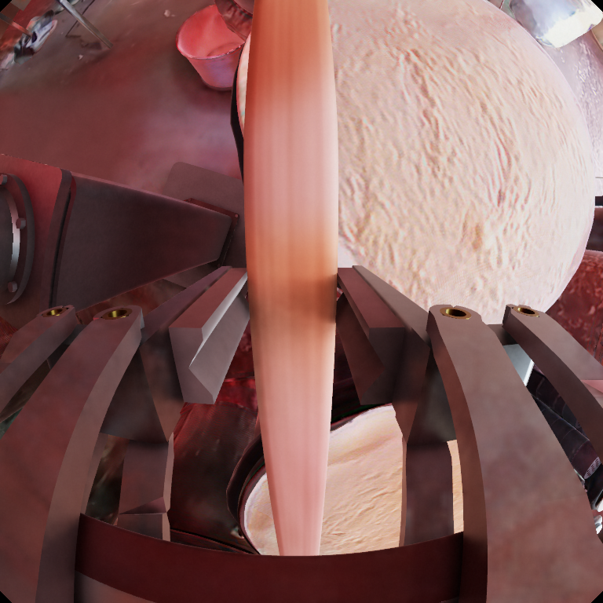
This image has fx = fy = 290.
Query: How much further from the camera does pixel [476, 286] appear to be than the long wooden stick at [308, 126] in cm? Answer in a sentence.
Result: Subtracting the depth of the long wooden stick at [308, 126] from that of pixel [476, 286] gives 12 cm.
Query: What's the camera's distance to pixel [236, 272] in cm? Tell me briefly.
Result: The range from the camera to pixel [236, 272] is 10 cm.
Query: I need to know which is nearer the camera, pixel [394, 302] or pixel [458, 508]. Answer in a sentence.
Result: When pixel [394, 302] and pixel [458, 508] are compared by distance to the camera, the closer is pixel [394, 302].
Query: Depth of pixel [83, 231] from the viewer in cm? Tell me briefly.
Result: The camera depth at pixel [83, 231] is 23 cm.
